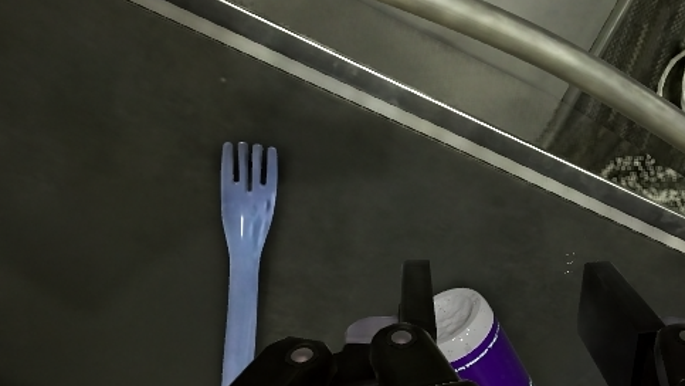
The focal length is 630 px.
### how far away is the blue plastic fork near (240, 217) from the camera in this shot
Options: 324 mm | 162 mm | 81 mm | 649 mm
324 mm

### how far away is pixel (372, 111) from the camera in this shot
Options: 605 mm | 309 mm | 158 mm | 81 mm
309 mm

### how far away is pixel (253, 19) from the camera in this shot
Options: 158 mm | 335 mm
335 mm

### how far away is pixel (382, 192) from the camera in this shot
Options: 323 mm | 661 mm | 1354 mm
323 mm

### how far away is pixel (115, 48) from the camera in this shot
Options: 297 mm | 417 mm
297 mm

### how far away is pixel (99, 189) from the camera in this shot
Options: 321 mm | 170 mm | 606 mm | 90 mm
321 mm

